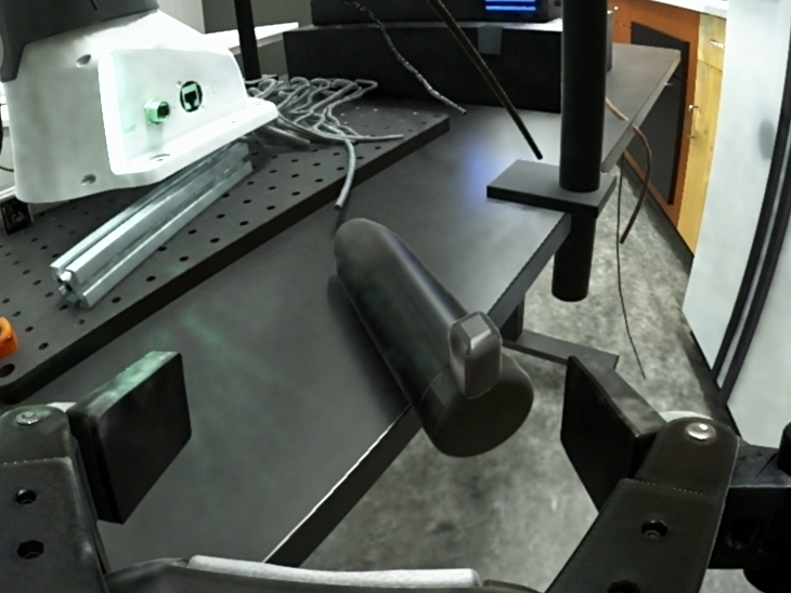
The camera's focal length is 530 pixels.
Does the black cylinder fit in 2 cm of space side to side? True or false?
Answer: false
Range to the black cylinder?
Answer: About 19.9 cm from the camera.
